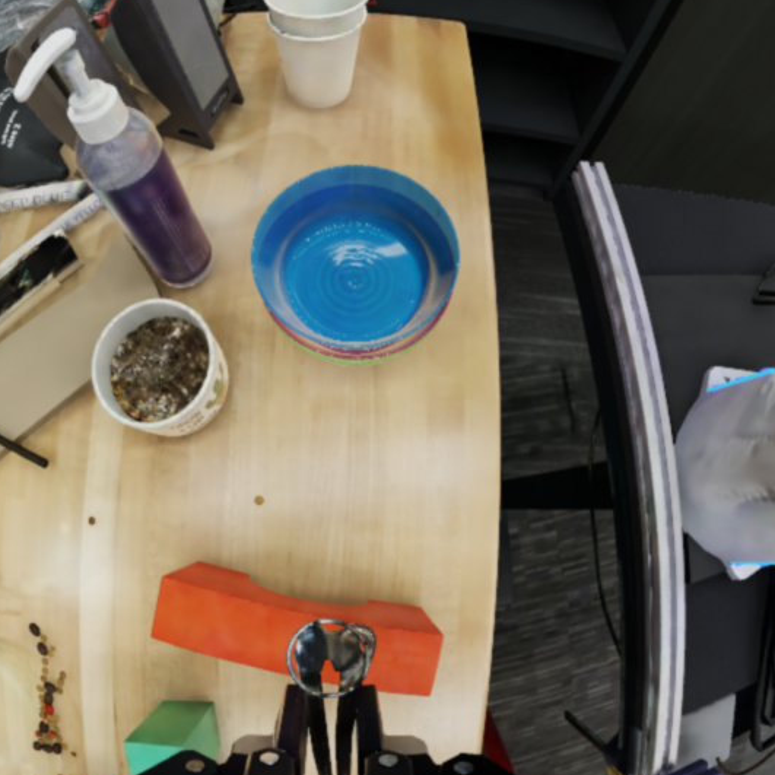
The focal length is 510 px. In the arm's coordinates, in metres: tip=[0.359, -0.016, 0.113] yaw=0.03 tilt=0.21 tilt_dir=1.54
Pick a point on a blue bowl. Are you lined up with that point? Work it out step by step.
Blue bowl: pixel (326, 237)
Spot straight below the gripper: (334, 640)
Offset right in the image ~ -0.006 m
Offset up in the image ~ 0.242 m
Image right, in the arm's axes = (cos(yaw), sin(yaw)) = (cos(0.03), sin(0.03)) = (1.000, 0.030)
Image up, in the arm's axes = (-sin(yaw), cos(yaw)) = (-0.030, 1.000)
Move = offset right * image right + offset up * image up = -0.006 * (1.000, 0.030) + 0.242 * (-0.030, 1.000) = (-0.013, 0.242) m
Target = tip + move = (0.359, -0.016) + (-0.013, 0.242) = (0.346, 0.226) m
Length of the move = sqrt((-0.013)**2 + 0.242**2) = 0.242 m
Lined up (within 0.02 m)? 0.242 >= 0.02, so no
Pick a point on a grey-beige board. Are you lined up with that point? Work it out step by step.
Grey-beige board: pixel (54, 375)
Spot straight below the gripper: (334, 640)
Offset right in the image ~ -0.204 m
Offset up in the image ~ 0.153 m
Image right, in the arm's axes = (cos(yaw), sin(yaw)) = (cos(0.03), sin(0.03)) = (1.000, 0.030)
Image up, in the arm's axes = (-sin(yaw), cos(yaw)) = (-0.030, 1.000)
Move = offset right * image right + offset up * image up = -0.204 * (1.000, 0.030) + 0.153 * (-0.030, 1.000) = (-0.209, 0.147) m
Target = tip + move = (0.359, -0.016) + (-0.209, 0.147) = (0.150, 0.131) m
Length of the move = sqrt((-0.209)**2 + 0.147**2) = 0.256 m
Lined up (within 0.02 m)? 0.256 >= 0.02, so no
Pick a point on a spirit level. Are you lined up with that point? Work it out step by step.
Spirit level: pixel (16, 297)
Spot straight below the gripper: (334, 640)
Offset right in the image ~ -0.252 m
Offset up in the image ~ 0.217 m
Image right, in the arm's axes = (cos(yaw), sin(yaw)) = (cos(0.03), sin(0.03)) = (1.000, 0.030)
Image up, in the arm's axes = (-sin(yaw), cos(yaw)) = (-0.030, 1.000)
Move = offset right * image right + offset up * image up = -0.252 * (1.000, 0.030) + 0.217 * (-0.030, 1.000) = (-0.259, 0.209) m
Target = tip + move = (0.359, -0.016) + (-0.259, 0.209) = (0.100, 0.193) m
Length of the move = sqrt((-0.259)**2 + 0.209**2) = 0.333 m
Lined up (within 0.02 m)? 0.333 >= 0.02, so no
